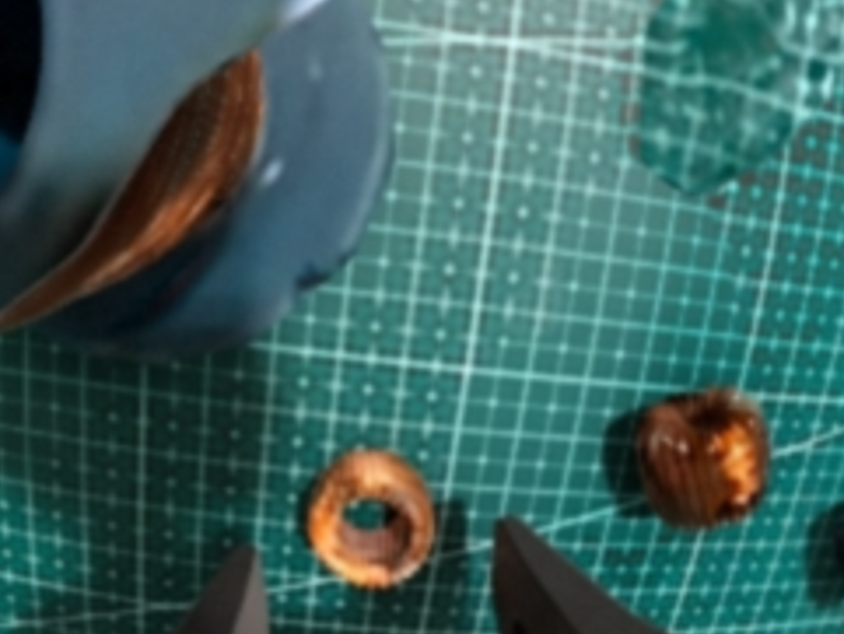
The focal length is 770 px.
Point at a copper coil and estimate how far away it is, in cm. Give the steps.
Position in the image: (411, 544)
Edge pixels: (371, 448), (371, 587)
Size in the image = 587 - 448 = 139 px
True size ≈ 2.1 cm
Depth = focal length × true size / size in the image = 770 × 2.1 / 139 = 11.6 cm
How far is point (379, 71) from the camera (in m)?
0.108
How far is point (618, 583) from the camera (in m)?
0.127
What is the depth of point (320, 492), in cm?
11.0
